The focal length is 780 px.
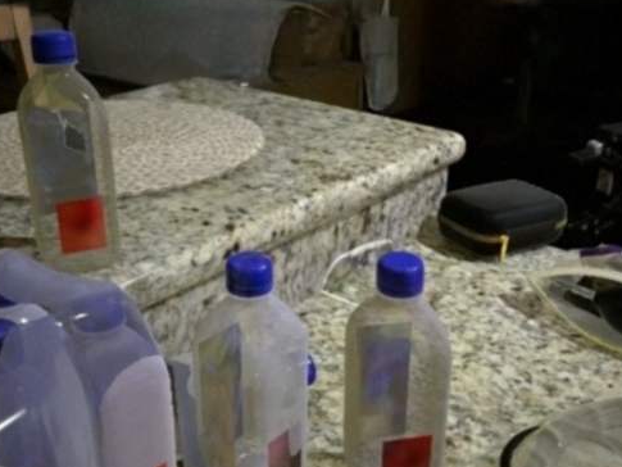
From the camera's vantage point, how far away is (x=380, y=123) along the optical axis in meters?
1.012

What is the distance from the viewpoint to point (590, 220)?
1.019 metres

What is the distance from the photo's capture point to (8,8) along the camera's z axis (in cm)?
130.9

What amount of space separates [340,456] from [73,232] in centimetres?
26.5

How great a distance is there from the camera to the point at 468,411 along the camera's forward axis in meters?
0.647

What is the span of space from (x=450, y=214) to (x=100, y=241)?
1.500 ft

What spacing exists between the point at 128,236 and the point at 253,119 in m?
0.383

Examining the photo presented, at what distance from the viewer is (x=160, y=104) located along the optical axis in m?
1.071

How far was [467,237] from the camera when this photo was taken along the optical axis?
0.908 meters

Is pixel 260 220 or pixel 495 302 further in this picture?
pixel 495 302

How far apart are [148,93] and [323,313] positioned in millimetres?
524

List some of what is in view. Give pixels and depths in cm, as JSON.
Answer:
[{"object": "translucent bottle", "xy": [377, 394], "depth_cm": 49.9}, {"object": "round woven placemat", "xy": [180, 139], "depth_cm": 92.6}, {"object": "black case", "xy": [468, 217], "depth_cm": 90.2}]

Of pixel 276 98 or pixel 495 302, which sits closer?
pixel 495 302

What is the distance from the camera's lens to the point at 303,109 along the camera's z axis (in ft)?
3.520

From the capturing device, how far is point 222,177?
821mm

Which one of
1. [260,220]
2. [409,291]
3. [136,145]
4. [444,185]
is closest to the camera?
[409,291]

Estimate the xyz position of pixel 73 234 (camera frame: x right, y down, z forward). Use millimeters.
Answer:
(-181, 0, 599)

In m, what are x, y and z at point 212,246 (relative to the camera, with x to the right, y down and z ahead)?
(-0.085, 0.012, 0.677)
